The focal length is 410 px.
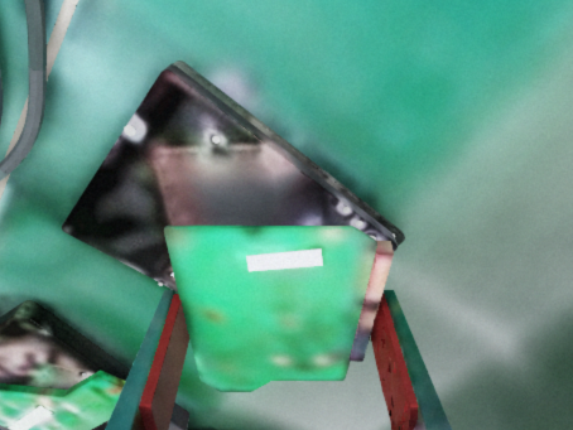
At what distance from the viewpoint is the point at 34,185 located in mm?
203

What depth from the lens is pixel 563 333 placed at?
265mm

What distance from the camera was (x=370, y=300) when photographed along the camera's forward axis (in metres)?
0.13

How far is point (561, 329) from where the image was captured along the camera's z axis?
0.26 meters

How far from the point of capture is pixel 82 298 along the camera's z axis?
242 millimetres

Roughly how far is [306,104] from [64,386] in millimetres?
233

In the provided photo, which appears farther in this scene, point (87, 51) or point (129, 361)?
point (129, 361)

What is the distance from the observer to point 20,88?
0.586 feet

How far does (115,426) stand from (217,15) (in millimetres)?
147

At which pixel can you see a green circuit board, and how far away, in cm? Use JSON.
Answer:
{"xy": [327, 278], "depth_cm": 12.9}

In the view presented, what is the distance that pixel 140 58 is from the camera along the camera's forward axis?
0.17 metres

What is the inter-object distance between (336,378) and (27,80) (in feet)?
0.59

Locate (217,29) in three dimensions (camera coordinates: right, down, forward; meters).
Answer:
(-0.028, -0.074, 0.168)

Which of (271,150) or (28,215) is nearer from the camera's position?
(271,150)

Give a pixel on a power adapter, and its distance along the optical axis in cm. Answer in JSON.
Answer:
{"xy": [33, 71], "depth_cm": 16.5}

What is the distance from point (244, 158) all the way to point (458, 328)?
0.18 meters

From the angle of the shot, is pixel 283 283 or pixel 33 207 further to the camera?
pixel 33 207

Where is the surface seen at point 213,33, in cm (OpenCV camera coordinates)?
(-2.9, -7.3, 16.9)

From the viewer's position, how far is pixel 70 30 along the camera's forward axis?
167 millimetres
